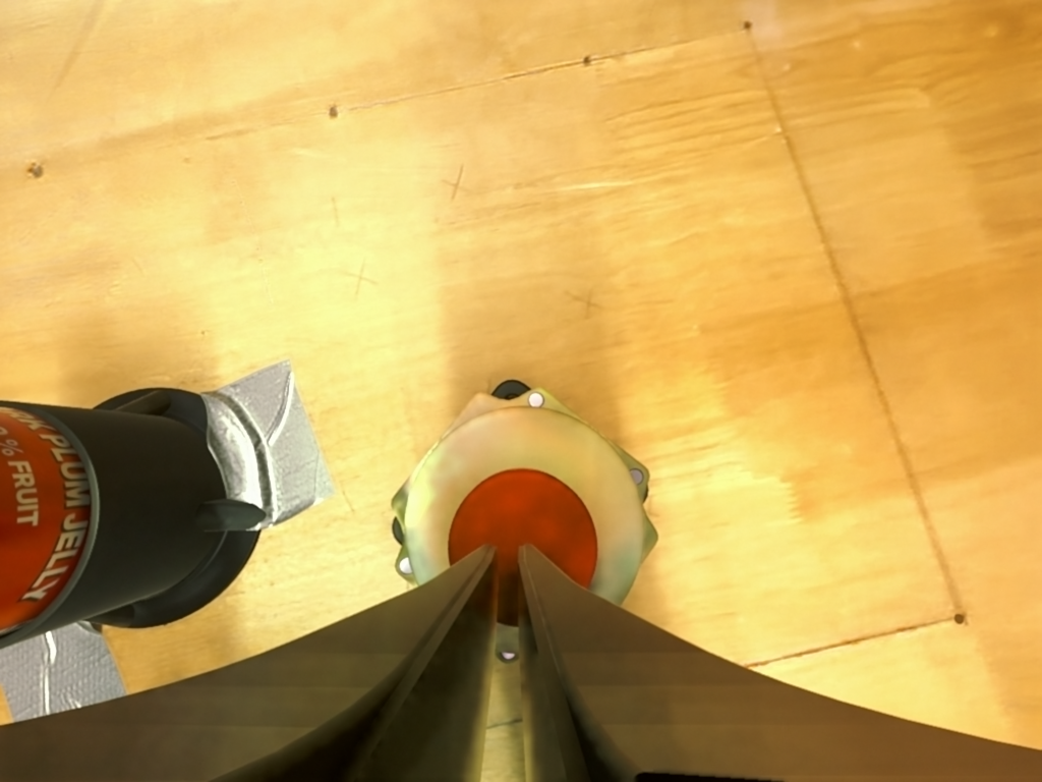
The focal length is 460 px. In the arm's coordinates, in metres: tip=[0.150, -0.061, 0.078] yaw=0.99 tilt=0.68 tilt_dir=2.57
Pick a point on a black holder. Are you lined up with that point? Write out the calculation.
Black holder: pixel (186, 548)
Going straight down, the gripper lands at: (511, 541)
Gap right in the picture ≈ -0.132 m
Gap up in the picture ≈ -0.015 m
Picture right, in the arm's axes = (cos(yaw), sin(yaw)) = (cos(0.99), sin(0.99)) = (0.549, 0.836)
Picture up, in the arm's axes = (-sin(yaw), cos(yaw)) = (-0.836, 0.549)
Move = gap right × picture right + gap up × picture up = -0.132 × (0.549, 0.836) + (-0.015) × (-0.836, 0.549) = (-0.060, -0.119) m
Target = tip + move = (0.150, -0.061) + (-0.060, -0.119) = (0.090, -0.180) m
Length of the move = √((-0.060)² + (-0.119)²) = 0.133 m
Lined up (within 0.02 m)? 0.133 ≥ 0.02, so no
